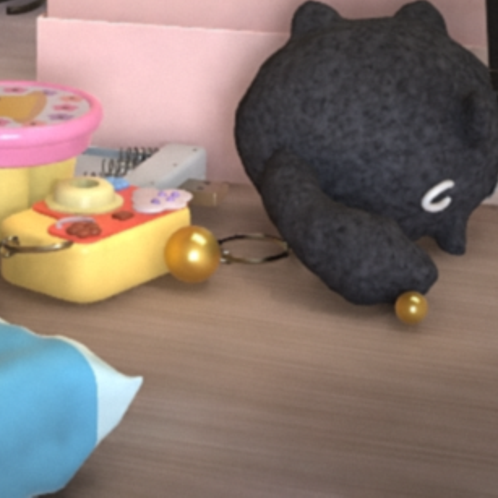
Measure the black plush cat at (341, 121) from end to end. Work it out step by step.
True size ~ 7.5 cm
Opposite edges: (258, 71), (478, 206)
Apparent size = sqrt((478 - 258)**2 + (206 - 71)**2) = 258 px
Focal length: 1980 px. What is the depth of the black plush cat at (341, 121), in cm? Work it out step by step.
Depth = focal length * true size / apparent size = 1980 * 7.5 / 258 = 57.6 cm
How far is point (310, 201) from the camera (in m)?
0.542
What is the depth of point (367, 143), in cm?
55.5
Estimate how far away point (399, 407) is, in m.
0.470
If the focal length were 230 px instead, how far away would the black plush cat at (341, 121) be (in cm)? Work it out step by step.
Depth = focal length * true size / apparent size = 230 * 7.5 / 258 = 6.7 cm
